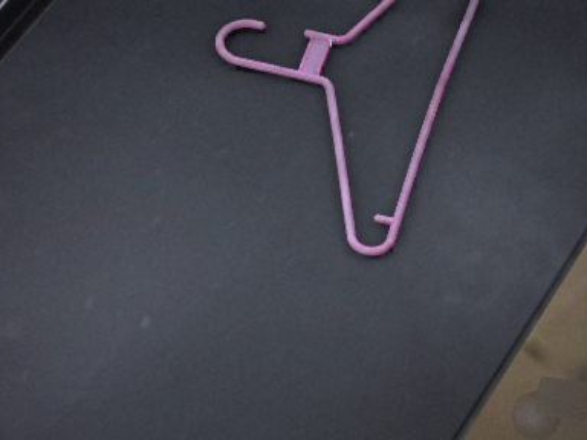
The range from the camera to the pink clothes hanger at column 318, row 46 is 2.26 m.
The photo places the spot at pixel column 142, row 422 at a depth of 2.01 m.
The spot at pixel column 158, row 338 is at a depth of 2.06 m.
